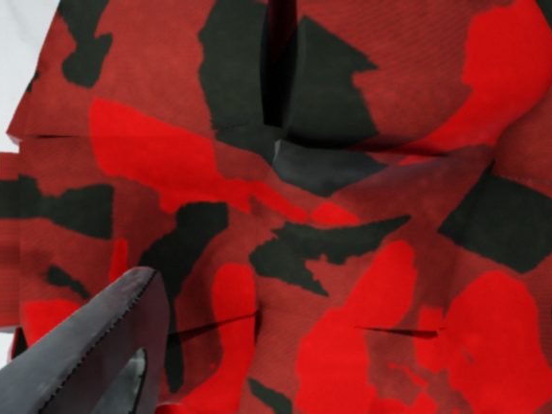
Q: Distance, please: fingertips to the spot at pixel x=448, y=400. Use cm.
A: around 10.3cm
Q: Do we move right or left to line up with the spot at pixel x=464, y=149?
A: right
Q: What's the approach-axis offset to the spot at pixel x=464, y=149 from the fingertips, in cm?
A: around 5.4cm
